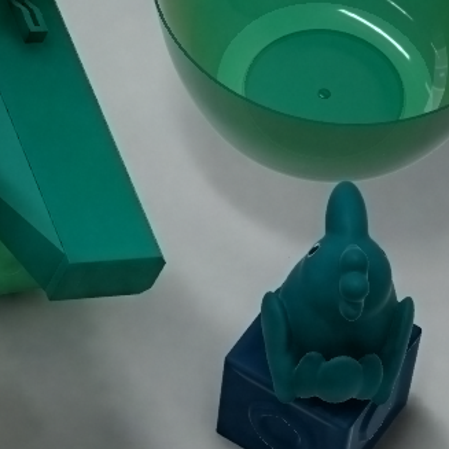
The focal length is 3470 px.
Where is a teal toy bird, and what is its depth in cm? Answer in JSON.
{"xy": [337, 338], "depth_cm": 125.5}
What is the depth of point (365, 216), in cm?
125.1
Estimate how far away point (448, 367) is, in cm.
135.1
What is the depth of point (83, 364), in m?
1.35
